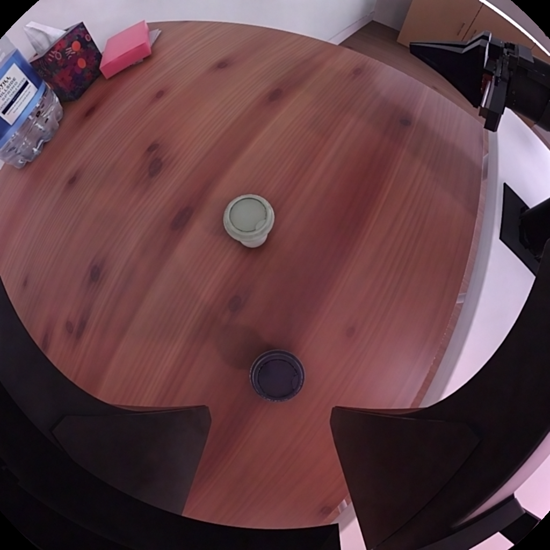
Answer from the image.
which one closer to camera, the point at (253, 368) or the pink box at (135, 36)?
I'd say the point at (253, 368).

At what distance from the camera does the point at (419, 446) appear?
About 3.7 cm from the camera.

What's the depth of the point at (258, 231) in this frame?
16.4 cm from the camera.

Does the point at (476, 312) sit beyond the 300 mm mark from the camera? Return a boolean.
false

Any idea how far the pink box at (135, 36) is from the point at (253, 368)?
The distance is about 53.3 cm.

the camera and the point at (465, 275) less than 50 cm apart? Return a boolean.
false

